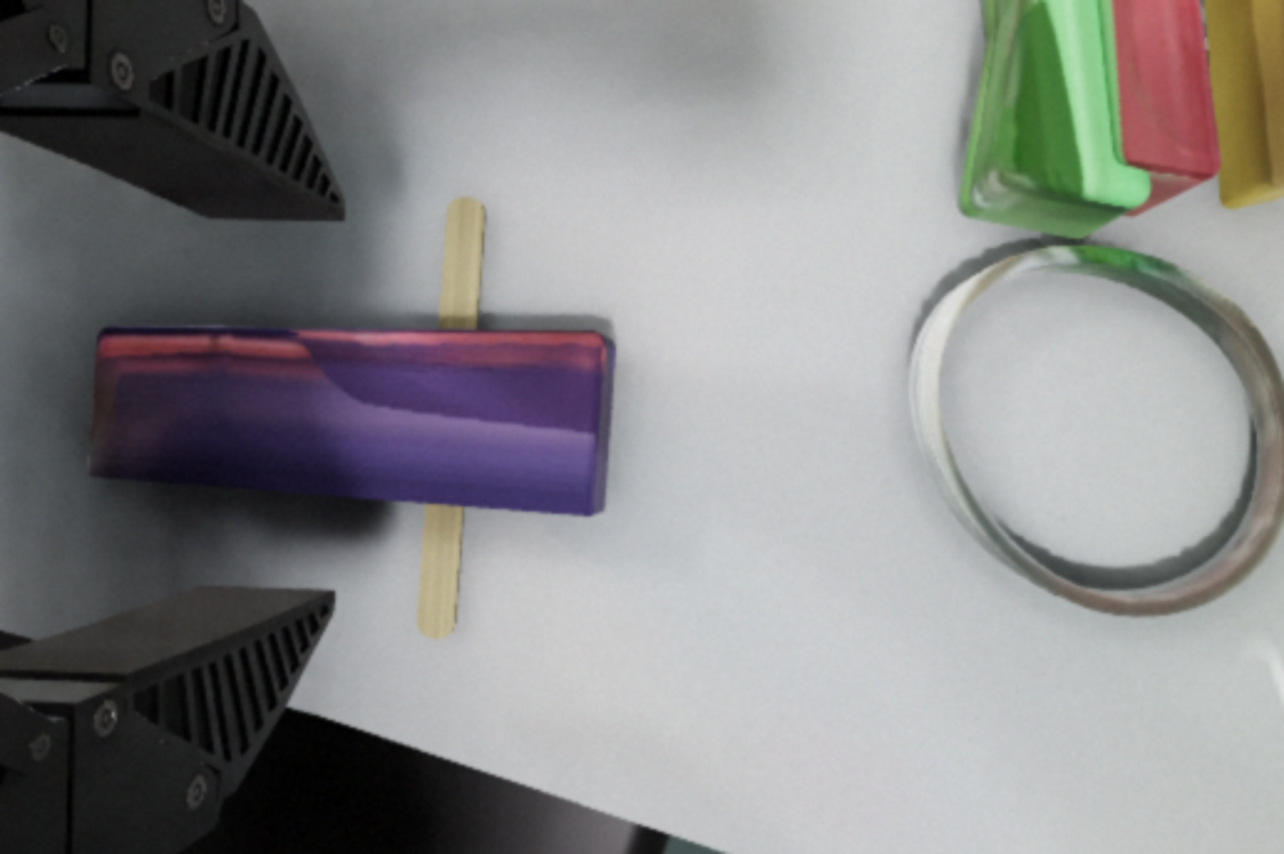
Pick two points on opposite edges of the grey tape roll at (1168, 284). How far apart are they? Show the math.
True size ≈ 8.3 cm
Edge pixels: (1102, 246), (1102, 613)
Size in the image = 613 - 246 = 367 px
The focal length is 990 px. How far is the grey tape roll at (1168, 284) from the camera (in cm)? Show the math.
Distance = focal length * true size / size in the image = 990 * 8.3 / 367 = 22.4 cm
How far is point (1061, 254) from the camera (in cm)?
22.5
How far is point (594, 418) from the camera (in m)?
0.222
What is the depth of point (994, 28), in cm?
23.3
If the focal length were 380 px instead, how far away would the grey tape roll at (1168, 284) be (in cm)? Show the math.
Distance = focal length * true size / size in the image = 380 * 8.3 / 367 = 8.6 cm
